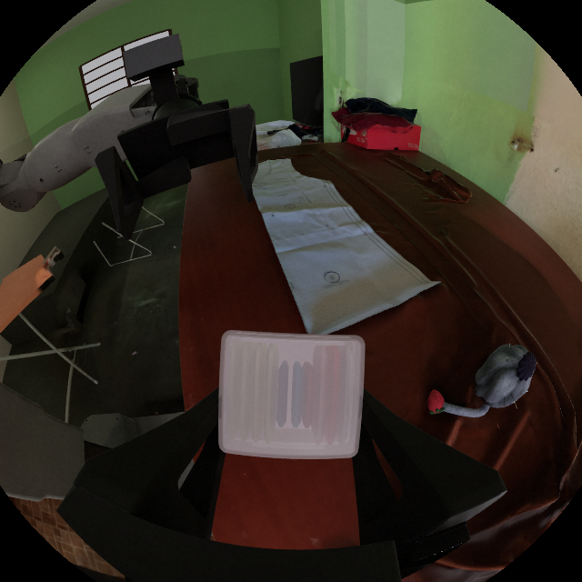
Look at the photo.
Between the maroon folded fabric at pixel (384, 117) and the translucent plastic box at pixel (280, 377), which is further from where the shot was taken?
maroon folded fabric

Between the surface at (467, 322) and the grey pincushion at pixel (505, 372), which is further from where the shot was taken?
surface at (467, 322)

Between the surface at (292, 165) and the surface at (198, 407), which is further from where the shot was taken?
surface at (292, 165)

